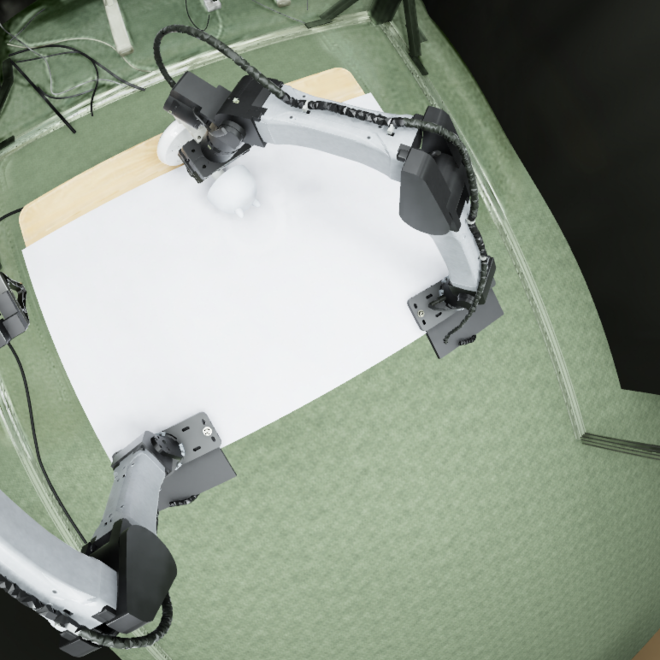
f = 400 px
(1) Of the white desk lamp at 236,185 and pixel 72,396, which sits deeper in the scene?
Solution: Of the two, the white desk lamp at 236,185 and pixel 72,396, the farther is pixel 72,396.
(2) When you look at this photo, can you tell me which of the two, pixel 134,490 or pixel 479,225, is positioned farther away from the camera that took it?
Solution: Between pixel 134,490 and pixel 479,225, the one lying at greater depth is pixel 479,225.
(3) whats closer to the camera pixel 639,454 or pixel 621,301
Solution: Weighing pixel 639,454 against pixel 621,301 for camera distance, the nearer is pixel 639,454.
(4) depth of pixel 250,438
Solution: Seen from the camera, pixel 250,438 lies at a depth of 1250 millimeters.
